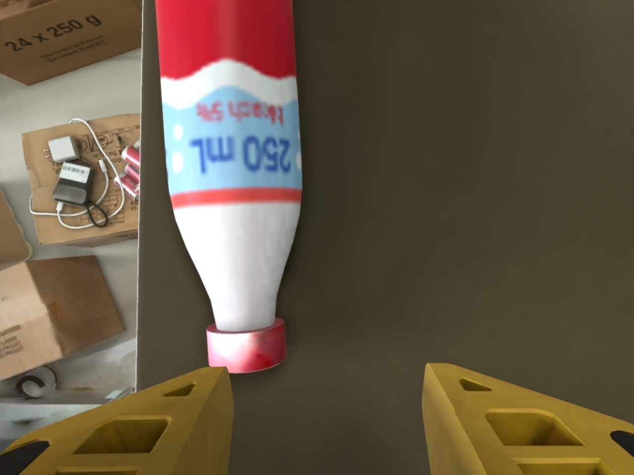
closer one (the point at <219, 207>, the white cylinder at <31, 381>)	the point at <219, 207>
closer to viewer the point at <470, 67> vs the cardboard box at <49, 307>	the point at <470, 67>
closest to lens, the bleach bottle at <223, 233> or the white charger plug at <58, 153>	the bleach bottle
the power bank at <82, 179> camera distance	90.0 centimeters
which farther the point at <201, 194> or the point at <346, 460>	the point at <346, 460>
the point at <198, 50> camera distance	12.9 centimeters
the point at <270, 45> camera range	13.5 centimeters
